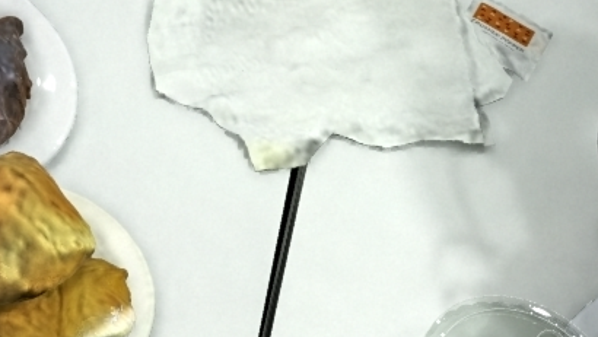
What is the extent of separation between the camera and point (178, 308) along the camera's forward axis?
1.405 m

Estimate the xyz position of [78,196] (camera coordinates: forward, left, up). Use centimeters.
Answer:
(141.4, 13.2, -1.7)

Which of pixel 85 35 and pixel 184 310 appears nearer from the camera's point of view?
pixel 184 310

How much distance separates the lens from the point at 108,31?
1.524 m

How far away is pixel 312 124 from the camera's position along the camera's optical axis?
1519 millimetres

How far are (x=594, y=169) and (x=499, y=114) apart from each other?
73 millimetres

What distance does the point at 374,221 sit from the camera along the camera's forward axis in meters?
1.496

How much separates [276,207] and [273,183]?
0.019 meters

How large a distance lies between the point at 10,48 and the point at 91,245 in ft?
0.544

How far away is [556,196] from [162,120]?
0.876ft

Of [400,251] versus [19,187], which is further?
[400,251]

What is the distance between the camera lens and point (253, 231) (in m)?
1.460

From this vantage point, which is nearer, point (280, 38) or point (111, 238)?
point (111, 238)

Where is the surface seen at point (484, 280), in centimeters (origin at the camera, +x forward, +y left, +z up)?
(149.5, -11.7, -7.0)

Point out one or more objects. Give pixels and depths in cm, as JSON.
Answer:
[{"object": "golden bread roll", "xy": [32, 226], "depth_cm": 132.3}, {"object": "white napkin", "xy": [426, 76], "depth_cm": 158.0}]

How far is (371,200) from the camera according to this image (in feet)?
4.940

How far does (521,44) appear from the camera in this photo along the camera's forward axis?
1.632m

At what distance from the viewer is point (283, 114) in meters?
1.521
